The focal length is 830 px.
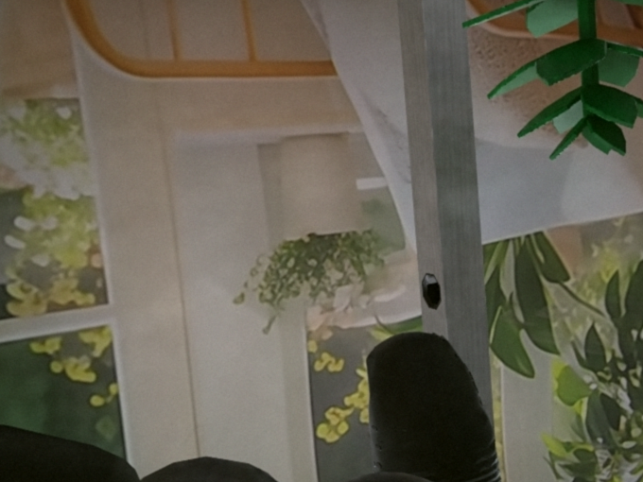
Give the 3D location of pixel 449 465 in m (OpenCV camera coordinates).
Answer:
(0.019, 0.033, 0.124)

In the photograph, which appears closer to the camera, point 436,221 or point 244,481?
point 244,481

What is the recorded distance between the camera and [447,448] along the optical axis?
12.5 cm

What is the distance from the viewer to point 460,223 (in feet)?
0.89

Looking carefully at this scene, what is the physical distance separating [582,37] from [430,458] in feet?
0.41

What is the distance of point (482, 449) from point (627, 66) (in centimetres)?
13.2

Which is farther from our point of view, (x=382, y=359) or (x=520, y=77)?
(x=520, y=77)

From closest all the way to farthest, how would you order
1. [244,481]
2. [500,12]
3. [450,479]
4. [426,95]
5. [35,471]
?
[35,471] < [244,481] < [450,479] < [500,12] < [426,95]

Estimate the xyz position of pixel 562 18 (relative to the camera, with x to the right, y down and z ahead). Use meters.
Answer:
(0.065, -0.060, 0.227)

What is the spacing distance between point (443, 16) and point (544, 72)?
0.260ft

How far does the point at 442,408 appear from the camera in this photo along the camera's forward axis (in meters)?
0.13

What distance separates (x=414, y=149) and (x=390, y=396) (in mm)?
158

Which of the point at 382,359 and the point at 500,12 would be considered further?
the point at 500,12

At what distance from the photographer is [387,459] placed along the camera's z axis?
12.8 centimetres

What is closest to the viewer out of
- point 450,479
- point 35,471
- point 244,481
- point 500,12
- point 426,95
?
point 35,471

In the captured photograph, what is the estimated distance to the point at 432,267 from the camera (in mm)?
276

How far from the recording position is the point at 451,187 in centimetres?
27.0

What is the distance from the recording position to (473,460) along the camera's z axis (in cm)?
12.5

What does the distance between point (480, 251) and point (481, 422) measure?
0.15 m

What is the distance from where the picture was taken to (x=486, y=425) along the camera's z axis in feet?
0.42

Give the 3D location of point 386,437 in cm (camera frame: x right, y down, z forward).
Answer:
(1.0, 3.0, 12.9)

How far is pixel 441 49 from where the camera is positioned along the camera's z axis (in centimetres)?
26.5

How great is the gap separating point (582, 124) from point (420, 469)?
115 mm
